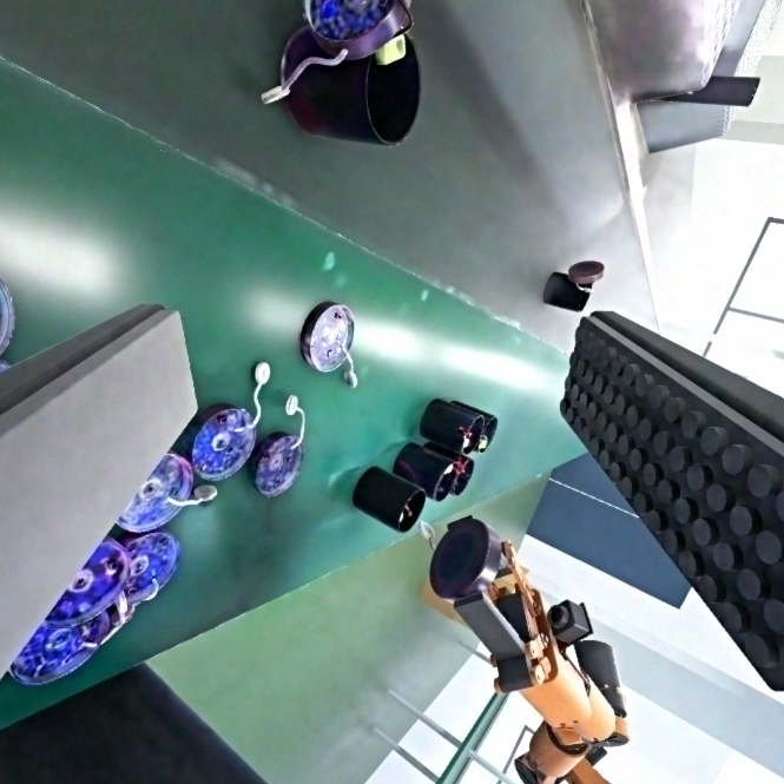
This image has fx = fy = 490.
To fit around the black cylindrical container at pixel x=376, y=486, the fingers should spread 60 millimetres.
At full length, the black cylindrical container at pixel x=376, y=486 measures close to 93 millimetres.
